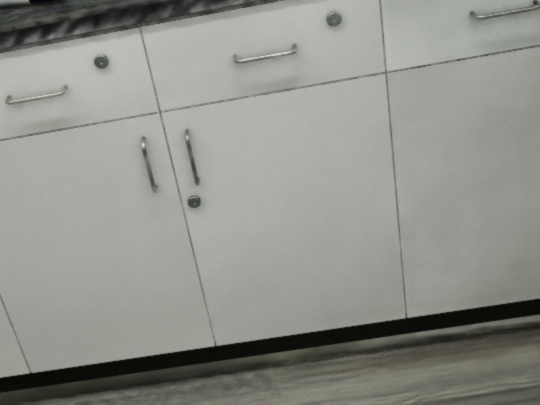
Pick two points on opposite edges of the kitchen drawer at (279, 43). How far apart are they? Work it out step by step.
Actual size ≈ 39.5 cm
Endpoints: (150, 67), (380, 25)
Size in the image = √((380 - 150)² + (67 - 25)²) = 234 px
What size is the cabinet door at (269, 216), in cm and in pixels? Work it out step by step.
Actual size ≈ 39.4 cm
Endpoints: (189, 231), (394, 195)
Size in the image = √((394 - 189)² + (231 - 195)²) = 208 px
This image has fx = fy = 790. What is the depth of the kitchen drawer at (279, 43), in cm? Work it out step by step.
Depth = focal length × actual size / size in the image = 790 × 39.5 / 234 = 133.4 cm
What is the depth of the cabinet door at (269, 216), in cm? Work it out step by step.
Depth = focal length × actual size / size in the image = 790 × 39.4 / 208 = 149.6 cm
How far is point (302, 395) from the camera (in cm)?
164.0
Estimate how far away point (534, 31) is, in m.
1.321
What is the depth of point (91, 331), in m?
1.635
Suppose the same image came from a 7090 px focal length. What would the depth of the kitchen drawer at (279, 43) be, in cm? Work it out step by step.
Depth = focal length × actual size / size in the image = 7090 × 39.5 / 234 = 1196.8 cm
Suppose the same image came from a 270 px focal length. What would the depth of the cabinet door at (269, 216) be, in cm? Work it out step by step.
Depth = focal length × actual size / size in the image = 270 × 39.4 / 208 = 51.1 cm
